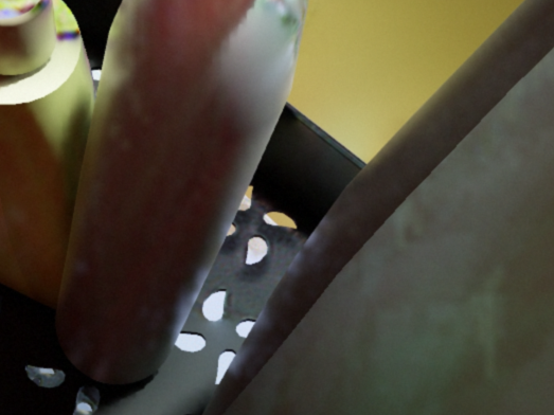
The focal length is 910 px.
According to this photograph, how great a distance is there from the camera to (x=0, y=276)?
189 mm

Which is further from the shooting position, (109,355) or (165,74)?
(109,355)

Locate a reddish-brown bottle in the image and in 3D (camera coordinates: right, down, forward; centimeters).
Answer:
(136, 235), at (-2.0, 0.4, 13.0)

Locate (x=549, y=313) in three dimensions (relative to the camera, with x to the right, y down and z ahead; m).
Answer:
(0.021, 0.008, 0.071)

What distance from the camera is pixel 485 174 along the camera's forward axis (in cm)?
7.6

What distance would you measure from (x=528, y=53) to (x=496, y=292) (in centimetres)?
1.9

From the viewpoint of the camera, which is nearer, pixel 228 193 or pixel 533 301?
pixel 533 301

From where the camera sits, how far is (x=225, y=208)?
0.416 ft

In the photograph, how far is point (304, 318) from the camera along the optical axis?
0.376ft

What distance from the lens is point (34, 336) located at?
0.188 meters

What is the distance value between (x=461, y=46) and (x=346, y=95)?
0.926ft

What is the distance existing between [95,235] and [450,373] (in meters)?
0.070

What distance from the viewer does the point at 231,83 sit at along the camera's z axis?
0.103 meters

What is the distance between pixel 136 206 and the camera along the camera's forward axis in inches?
4.91

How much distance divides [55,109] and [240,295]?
0.087m

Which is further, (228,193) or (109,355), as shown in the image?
(109,355)

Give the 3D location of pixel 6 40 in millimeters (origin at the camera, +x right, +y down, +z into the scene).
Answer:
(-34, -21, 113)

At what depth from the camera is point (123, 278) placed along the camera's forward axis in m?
0.142
